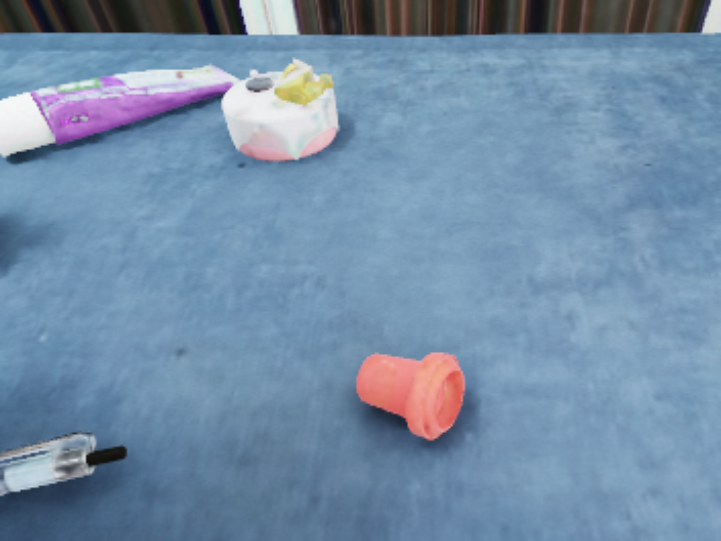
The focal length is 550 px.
**Looking at this photo, what's the depth of the small stopper shaped toy at column 425, row 386? Measure in millimeters.**
184 millimetres

**camera to the tube at column 87, row 111 distance pls
Measure in millimeters.**
360 millimetres

**Roughly how long would you say the tube at column 87, row 111 is? Measure in millimeters.**
131 millimetres

**Not the pixel distance, the real one: how far is the small stopper shaped toy at column 425, row 386 from the tube at column 87, row 111? Measure in millimeters.**
323 millimetres

